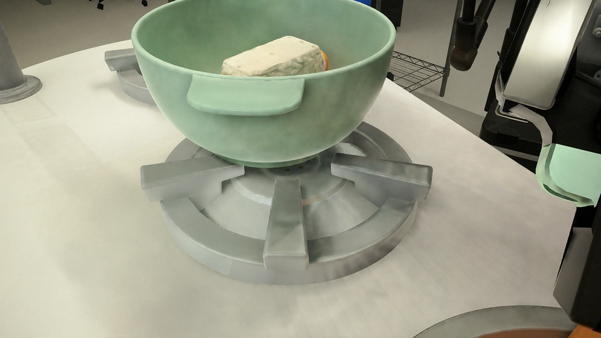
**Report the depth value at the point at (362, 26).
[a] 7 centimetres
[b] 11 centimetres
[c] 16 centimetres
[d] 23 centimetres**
[d] 23 centimetres

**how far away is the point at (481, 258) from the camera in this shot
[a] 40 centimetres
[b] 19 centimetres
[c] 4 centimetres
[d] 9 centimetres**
[b] 19 centimetres

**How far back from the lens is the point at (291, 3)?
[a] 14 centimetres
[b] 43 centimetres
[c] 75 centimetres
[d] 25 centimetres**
[d] 25 centimetres

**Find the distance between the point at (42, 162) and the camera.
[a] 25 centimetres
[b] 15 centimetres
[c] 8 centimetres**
[a] 25 centimetres

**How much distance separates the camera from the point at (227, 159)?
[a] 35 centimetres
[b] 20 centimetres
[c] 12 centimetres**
[b] 20 centimetres

